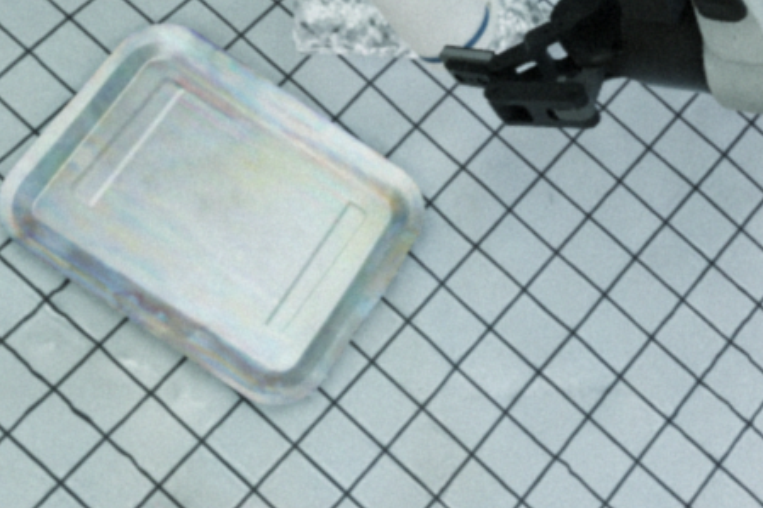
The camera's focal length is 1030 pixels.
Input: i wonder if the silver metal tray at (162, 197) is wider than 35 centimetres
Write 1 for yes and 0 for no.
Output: 0
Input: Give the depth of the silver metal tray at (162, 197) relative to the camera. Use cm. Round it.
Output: 72
